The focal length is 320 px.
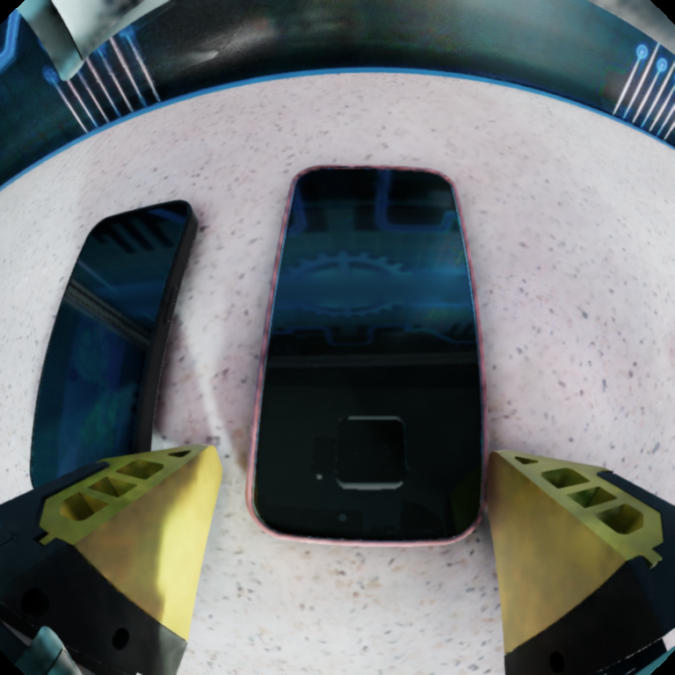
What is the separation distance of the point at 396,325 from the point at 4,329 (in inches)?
9.72

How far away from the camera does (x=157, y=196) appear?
0.150 metres

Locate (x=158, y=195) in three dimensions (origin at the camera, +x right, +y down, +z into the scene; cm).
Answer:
(-10.3, -8.2, 15.0)

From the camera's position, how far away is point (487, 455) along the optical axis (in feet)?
0.279

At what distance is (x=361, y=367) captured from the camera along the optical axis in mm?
98

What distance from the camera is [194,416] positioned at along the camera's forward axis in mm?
106

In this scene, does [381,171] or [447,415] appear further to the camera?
[381,171]

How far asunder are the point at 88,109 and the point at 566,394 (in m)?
0.469

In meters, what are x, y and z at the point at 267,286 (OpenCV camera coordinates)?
(-0.028, -0.020, 0.122)

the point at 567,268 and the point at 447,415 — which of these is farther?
the point at 567,268

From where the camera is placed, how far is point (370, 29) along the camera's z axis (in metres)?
0.178

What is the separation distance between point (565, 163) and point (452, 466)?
196 millimetres

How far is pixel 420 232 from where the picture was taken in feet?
0.377

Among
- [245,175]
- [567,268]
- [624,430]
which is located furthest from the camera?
[245,175]

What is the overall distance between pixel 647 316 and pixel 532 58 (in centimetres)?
26.4

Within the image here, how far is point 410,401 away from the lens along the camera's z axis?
0.093m

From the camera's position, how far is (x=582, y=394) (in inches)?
3.87
